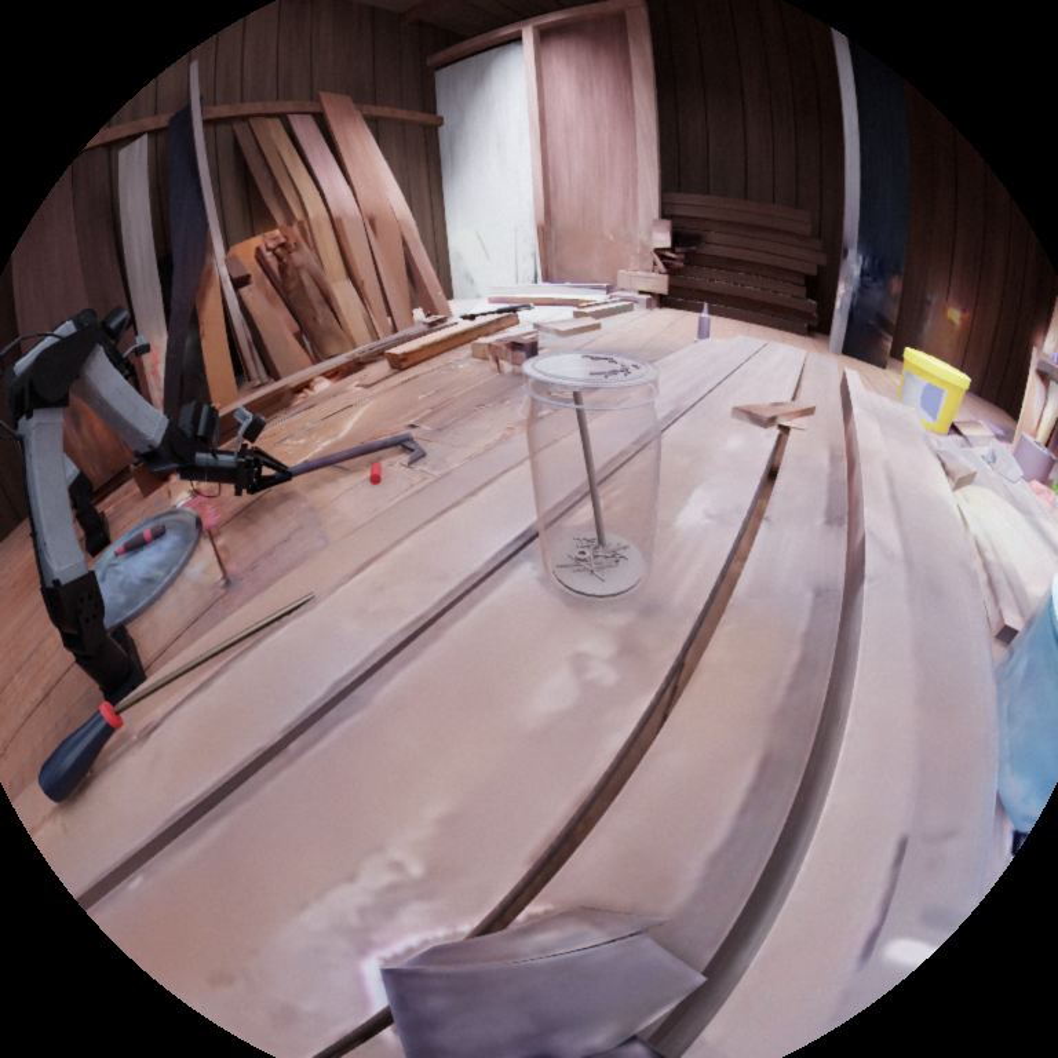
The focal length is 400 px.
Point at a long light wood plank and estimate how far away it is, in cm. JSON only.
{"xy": [482, 327], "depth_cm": 145.8}
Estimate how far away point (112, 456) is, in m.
0.740
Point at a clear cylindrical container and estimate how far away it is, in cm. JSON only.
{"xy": [594, 437], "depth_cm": 21.2}
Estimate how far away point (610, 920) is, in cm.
11.4
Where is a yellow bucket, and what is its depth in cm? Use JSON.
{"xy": [925, 375], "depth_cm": 75.0}
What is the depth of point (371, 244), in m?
1.527
